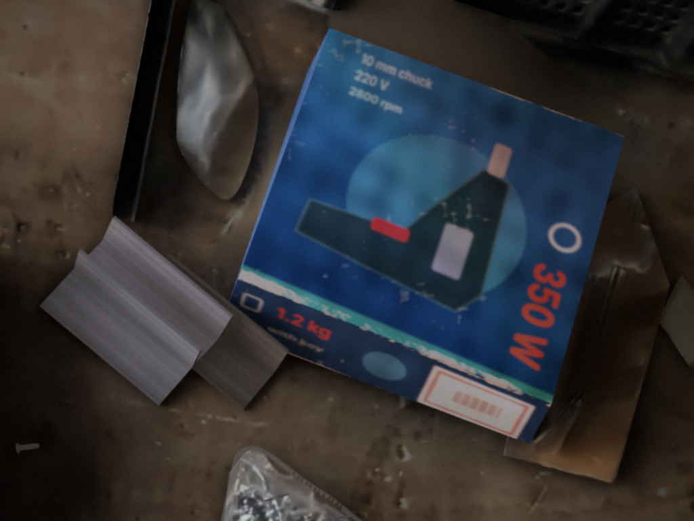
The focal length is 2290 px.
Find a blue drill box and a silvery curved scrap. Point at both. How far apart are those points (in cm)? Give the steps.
Blue drill box: pixel (461, 225), depth ≈ 140.2 cm
Silvery curved scrap: pixel (200, 138), depth ≈ 143.1 cm
Difference across the image ≈ 17.1 cm
Depth difference = 143.1 − 140.2 = 2.9 cm
Straight-line distance = √(difference across the image² + depth difference²) = √(17.1² + 2.9²) = 17.3 cm
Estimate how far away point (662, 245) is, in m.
1.513
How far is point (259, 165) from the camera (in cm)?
144.5
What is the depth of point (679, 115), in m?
1.566
